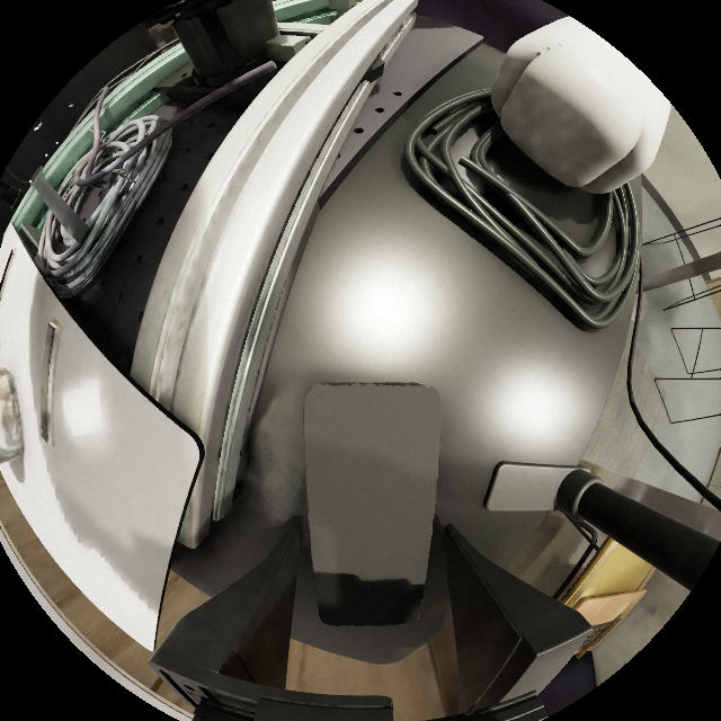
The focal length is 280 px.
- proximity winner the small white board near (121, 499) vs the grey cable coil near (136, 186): The small white board.
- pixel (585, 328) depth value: 129 millimeters.
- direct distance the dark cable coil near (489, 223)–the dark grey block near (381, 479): 130 millimeters.
